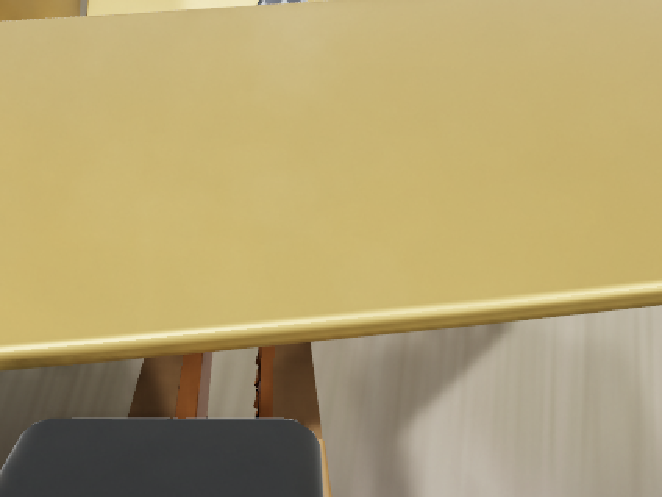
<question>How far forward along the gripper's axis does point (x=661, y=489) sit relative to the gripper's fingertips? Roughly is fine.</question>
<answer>12 centimetres.</answer>
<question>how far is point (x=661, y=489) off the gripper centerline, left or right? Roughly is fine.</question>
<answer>Right by 21 centimetres.</answer>
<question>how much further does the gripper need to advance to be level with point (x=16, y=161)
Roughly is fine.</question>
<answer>2 centimetres.</answer>
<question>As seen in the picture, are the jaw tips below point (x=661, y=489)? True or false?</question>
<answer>False.</answer>
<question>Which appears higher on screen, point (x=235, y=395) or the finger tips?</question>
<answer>The finger tips.</answer>
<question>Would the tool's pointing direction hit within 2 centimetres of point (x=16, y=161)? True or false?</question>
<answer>False.</answer>
